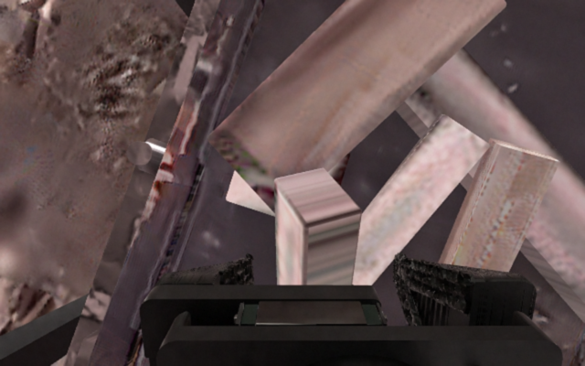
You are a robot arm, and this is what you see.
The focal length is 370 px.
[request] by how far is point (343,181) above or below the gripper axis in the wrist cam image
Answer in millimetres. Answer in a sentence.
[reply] The vertical component of point (343,181)'s offset from the gripper axis, in the wrist image, is 29 millimeters up.
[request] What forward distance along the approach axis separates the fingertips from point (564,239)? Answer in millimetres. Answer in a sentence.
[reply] Ignoring sideways offset, point (564,239) is ahead of the fingertips along the tool axis by 27 millimeters.
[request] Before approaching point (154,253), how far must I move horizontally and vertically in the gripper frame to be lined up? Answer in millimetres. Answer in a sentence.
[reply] To center point (154,253) on the tool axis, the gripper moves 113 millimeters left and 21 millimeters down.
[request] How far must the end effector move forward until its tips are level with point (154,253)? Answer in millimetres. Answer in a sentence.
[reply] The axial distance from the jaws to point (154,253) is 63 millimeters.
